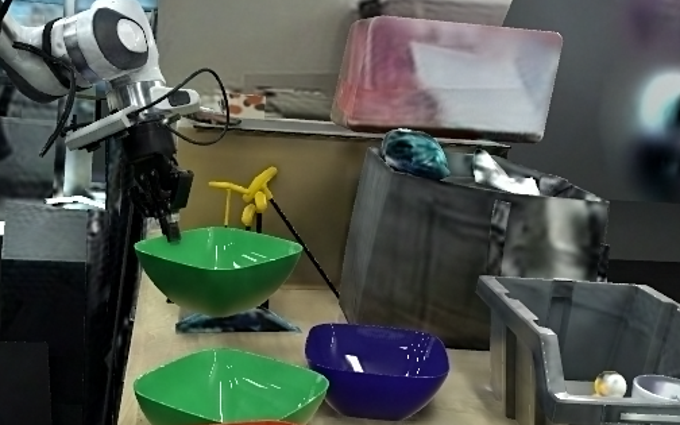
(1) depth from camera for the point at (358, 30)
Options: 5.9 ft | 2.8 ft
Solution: 5.9 ft
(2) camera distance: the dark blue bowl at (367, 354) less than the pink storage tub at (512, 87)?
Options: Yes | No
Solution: Yes
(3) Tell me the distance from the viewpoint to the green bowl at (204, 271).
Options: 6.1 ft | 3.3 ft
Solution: 3.3 ft
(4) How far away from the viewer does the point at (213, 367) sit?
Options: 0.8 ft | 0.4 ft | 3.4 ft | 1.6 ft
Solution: 3.4 ft
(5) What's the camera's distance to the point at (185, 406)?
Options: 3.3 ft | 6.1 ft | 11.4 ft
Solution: 3.3 ft
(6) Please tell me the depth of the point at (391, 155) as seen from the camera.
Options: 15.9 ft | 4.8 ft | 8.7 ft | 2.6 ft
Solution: 4.8 ft
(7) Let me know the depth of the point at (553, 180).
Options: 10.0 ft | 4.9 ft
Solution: 4.9 ft
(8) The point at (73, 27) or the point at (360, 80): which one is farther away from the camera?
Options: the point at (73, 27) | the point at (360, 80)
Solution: the point at (360, 80)
